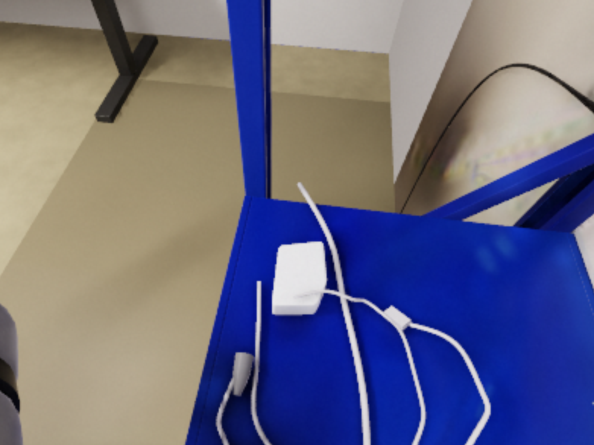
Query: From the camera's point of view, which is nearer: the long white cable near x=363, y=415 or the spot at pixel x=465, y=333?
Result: The long white cable near x=363, y=415
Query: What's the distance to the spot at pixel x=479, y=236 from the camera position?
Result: 0.445 m
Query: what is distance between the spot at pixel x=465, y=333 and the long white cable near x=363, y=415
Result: 0.140 m
